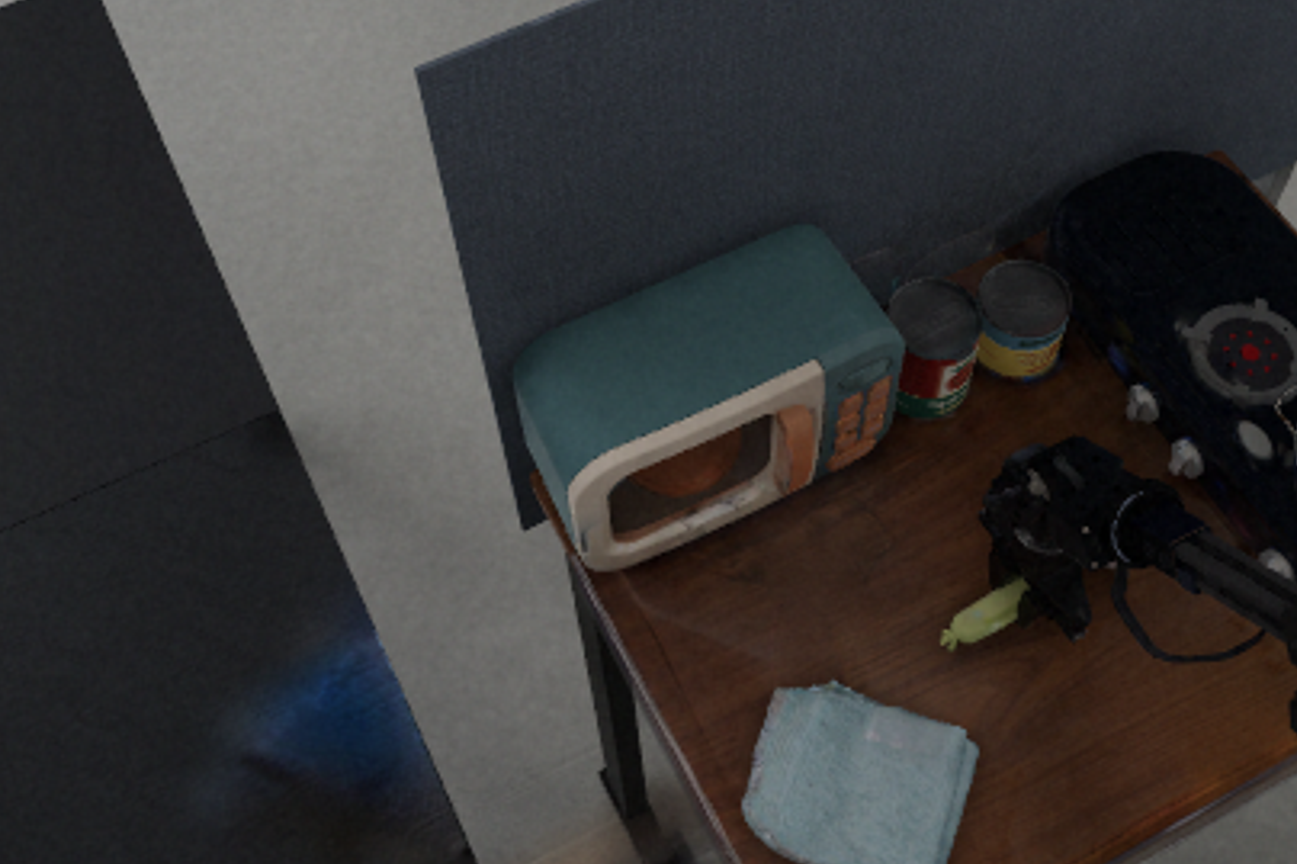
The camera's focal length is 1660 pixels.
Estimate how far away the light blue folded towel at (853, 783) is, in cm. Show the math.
Actual size ≈ 13.0 cm
Opposite edges: (754, 754), (961, 815)
Size in pixels = √((961 - 754)² + (815 - 754)²) = 216 px
Depth = focal length × actual size / size in pixels = 1660 × 13.0 / 216 = 99.9 cm
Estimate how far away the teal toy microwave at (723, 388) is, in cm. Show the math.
Actual size ≈ 23.7 cm
Opposite edges: (539, 471), (885, 317)
Size in pixels = √((885 - 539)² + (471 - 317)²) = 379 px
Depth = focal length × actual size / size in pixels = 1660 × 23.7 / 379 = 103.8 cm
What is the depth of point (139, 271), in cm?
120.6
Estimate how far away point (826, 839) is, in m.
0.991
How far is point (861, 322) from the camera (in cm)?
103.6
